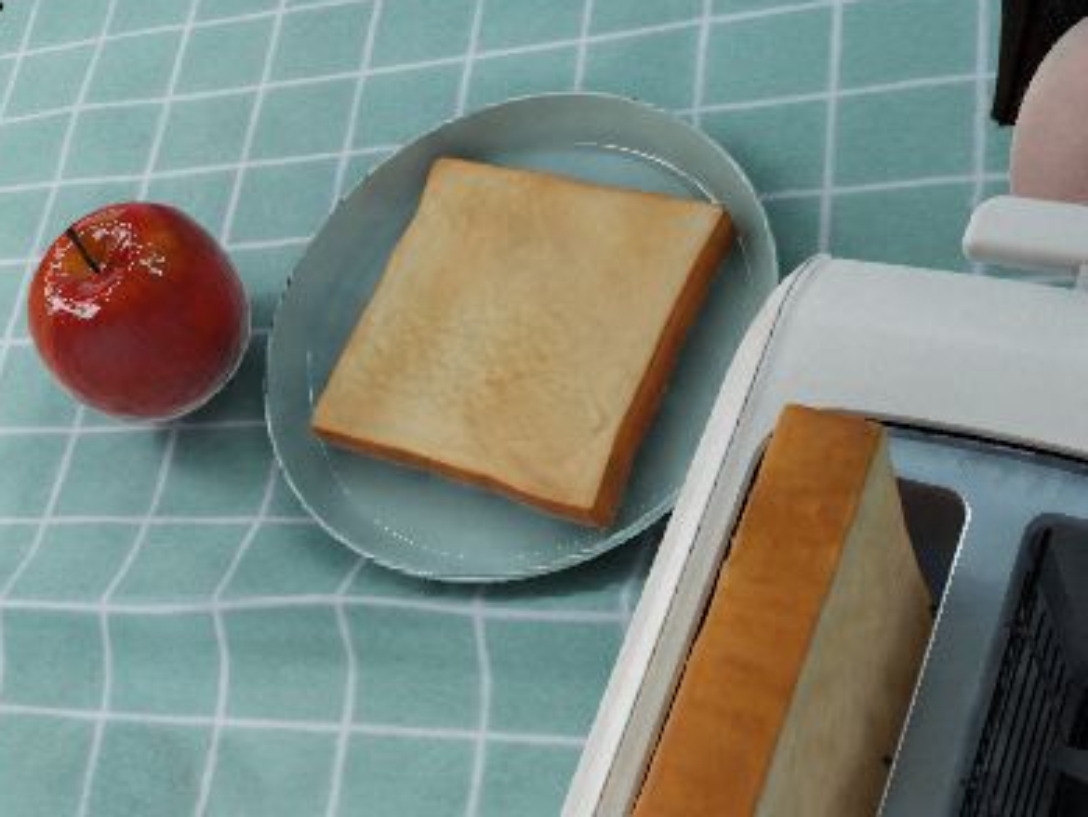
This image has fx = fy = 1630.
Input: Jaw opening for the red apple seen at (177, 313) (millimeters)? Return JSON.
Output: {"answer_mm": 78}
